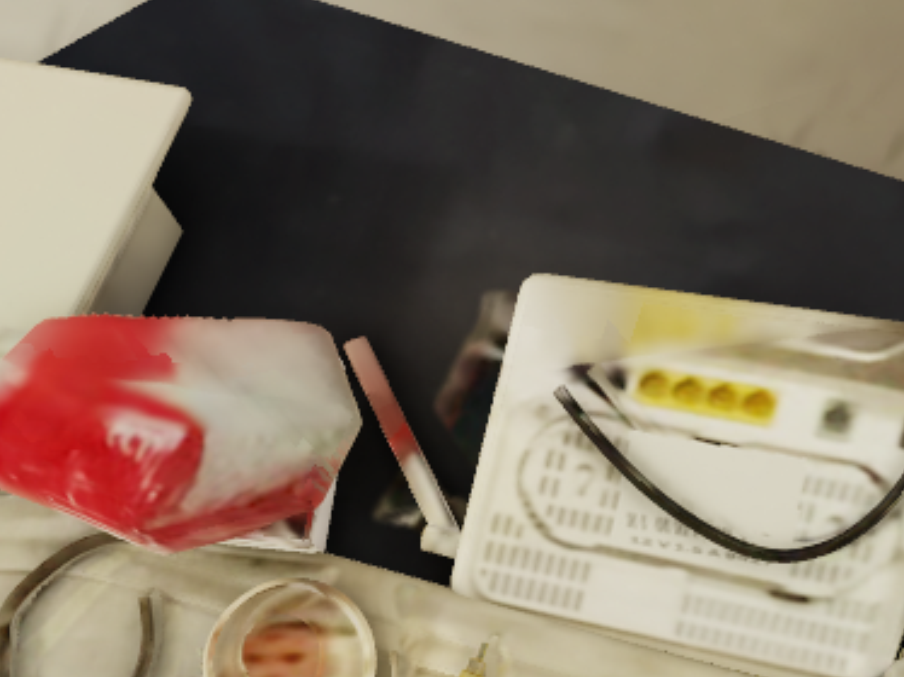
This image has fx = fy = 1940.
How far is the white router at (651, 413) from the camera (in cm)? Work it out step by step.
Physical span ≈ 15.7 cm
Opposite edges: (594, 630), (684, 292)
Apparent span = sqrt((684 - 594)^2 + (630 - 292)^2) = 350 px
Depth = focal length * physical span / apparent span = 1940 * 15.7 / 350 = 87.0 cm
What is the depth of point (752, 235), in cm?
96.9
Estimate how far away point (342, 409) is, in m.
0.824
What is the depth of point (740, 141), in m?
0.988
